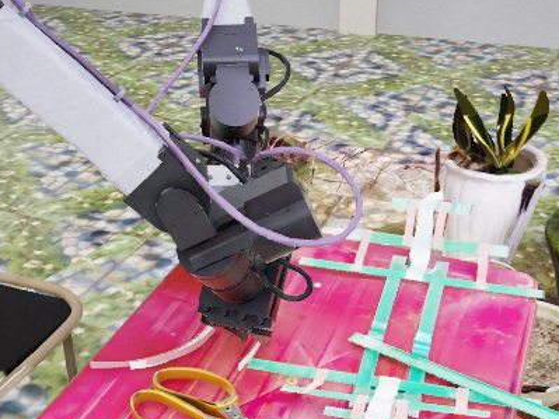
- What's the camera's distance to the point at (55, 380)? (Unit: cm)
- 171.5 cm
- Which one's nearer, the point at (348, 272) or the point at (229, 387)?
- the point at (229, 387)
- Can you estimate how far the point at (122, 213) is from the point at (388, 135)? (Unit: cm)
- 97.0 cm
- I want the depth gap: how far behind the point at (201, 271) is the point at (293, 318)? (Unit: cm)
- 23.5 cm
- Please report the distance between the lens and the point at (122, 213). (Unit: cm)
- 239.4 cm
- Where along the depth axis is the point at (388, 135), counting from the camera? (Unit: cm)
- 289.0 cm
